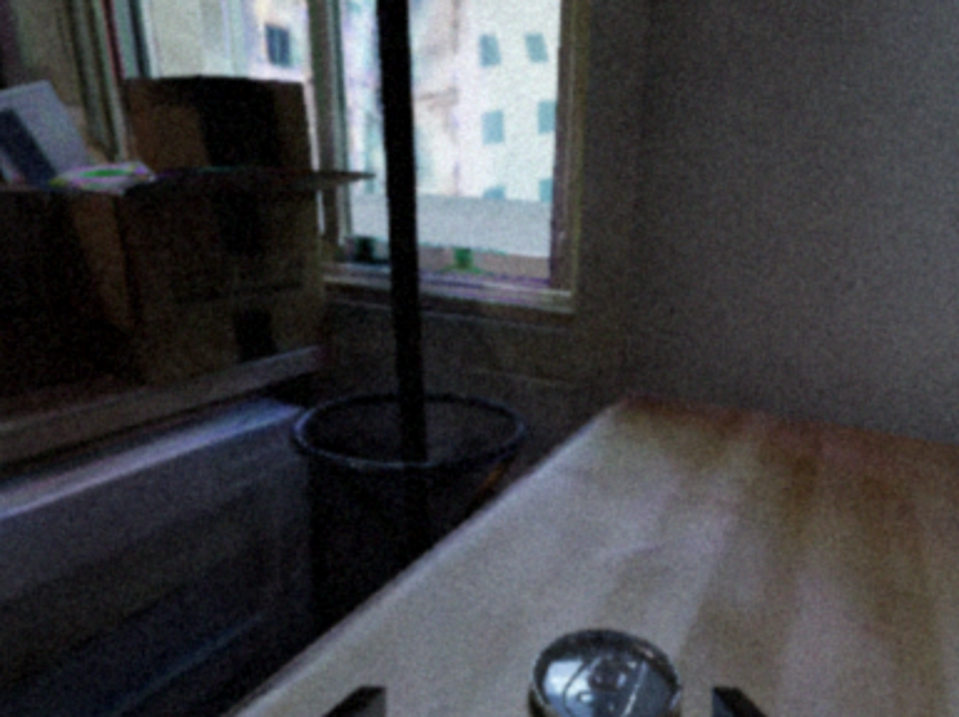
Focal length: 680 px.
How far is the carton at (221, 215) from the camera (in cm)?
98.7
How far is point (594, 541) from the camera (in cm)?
59.6
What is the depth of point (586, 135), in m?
0.963
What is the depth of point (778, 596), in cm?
53.1
